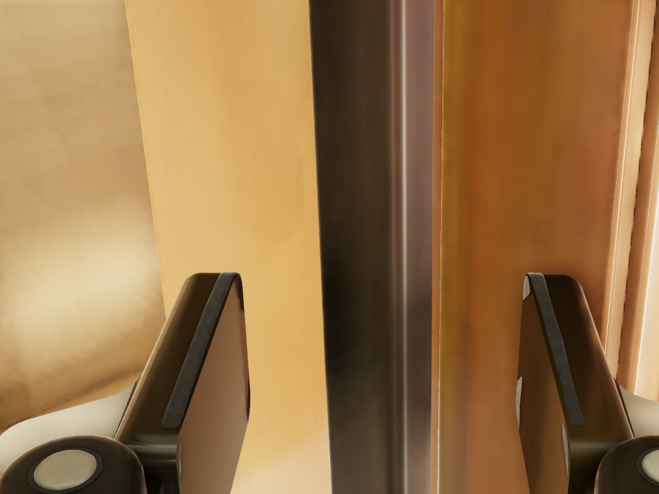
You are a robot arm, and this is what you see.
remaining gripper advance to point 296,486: 56 millimeters
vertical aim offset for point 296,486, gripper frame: Down 70 millimeters
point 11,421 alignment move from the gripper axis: Left 129 millimeters / down 123 millimeters
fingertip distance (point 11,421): 237 millimeters
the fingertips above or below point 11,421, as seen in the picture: Above
